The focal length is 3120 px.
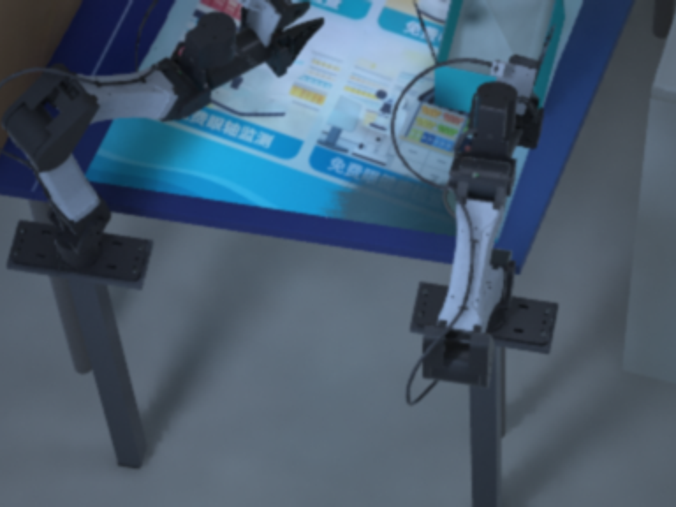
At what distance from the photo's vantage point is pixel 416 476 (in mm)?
5321

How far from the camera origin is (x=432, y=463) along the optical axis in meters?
5.331

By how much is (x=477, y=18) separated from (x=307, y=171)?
1.153 ft

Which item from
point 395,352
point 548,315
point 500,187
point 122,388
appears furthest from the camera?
point 395,352

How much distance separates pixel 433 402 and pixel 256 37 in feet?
3.449

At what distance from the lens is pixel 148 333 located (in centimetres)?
547.3

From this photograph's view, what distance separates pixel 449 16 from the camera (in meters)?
4.754

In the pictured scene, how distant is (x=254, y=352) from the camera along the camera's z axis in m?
5.446

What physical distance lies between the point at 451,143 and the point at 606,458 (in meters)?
0.808

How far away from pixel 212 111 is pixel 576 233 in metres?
0.959

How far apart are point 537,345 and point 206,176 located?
1.908 feet

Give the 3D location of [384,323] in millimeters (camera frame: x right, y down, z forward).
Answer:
(82, 122, 5461)

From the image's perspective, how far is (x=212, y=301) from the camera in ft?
18.034

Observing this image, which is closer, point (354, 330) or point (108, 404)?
point (108, 404)

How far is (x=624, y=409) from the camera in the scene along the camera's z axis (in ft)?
17.592

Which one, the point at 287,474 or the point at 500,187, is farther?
the point at 287,474

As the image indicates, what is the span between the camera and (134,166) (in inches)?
188.07

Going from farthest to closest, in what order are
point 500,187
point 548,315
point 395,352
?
point 395,352 > point 548,315 > point 500,187

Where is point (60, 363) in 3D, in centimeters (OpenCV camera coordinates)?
(-48.5, 19.3, 545.3)

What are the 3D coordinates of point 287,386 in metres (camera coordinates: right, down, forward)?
(-0.087, 0.231, 5.412)

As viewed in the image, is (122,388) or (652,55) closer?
(122,388)

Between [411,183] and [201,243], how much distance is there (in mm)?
891

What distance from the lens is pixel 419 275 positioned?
550.2 cm
